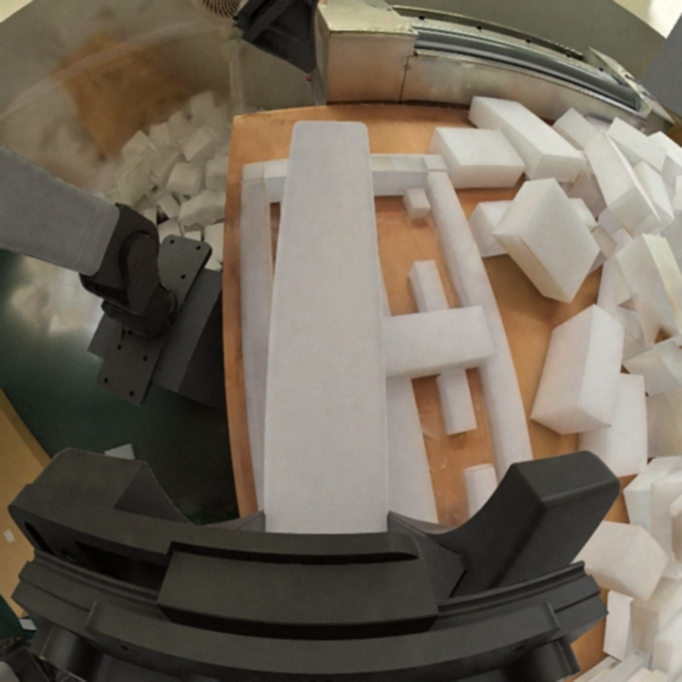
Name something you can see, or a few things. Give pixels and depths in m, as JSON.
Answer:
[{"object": "loose foam block", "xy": [652, 293], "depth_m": 0.251}, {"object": "long white foam bar", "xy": [343, 376], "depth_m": 0.140}, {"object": "white tilted foam block", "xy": [550, 259], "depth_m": 0.293}]

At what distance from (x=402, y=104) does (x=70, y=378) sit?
128.4cm

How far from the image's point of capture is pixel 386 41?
13.98 inches

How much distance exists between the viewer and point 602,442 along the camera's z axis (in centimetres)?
26.4

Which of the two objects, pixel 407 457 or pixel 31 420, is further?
pixel 31 420

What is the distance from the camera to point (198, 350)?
0.334 meters

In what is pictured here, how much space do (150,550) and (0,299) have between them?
189.5 centimetres

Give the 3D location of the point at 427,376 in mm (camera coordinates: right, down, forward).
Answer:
(86, 35, 323)

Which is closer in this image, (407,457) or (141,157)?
(407,457)

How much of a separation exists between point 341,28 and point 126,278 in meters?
0.444

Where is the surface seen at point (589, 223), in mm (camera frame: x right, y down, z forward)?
(340, -161, 350)

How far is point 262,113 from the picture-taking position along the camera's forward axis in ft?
1.465

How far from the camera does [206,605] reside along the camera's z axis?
0.080 feet

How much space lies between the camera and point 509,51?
15.46 inches

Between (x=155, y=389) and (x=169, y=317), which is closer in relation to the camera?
(x=169, y=317)

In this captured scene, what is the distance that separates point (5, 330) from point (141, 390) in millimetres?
1448

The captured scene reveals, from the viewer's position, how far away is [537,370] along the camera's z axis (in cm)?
33.0

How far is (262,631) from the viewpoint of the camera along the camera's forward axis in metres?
0.025
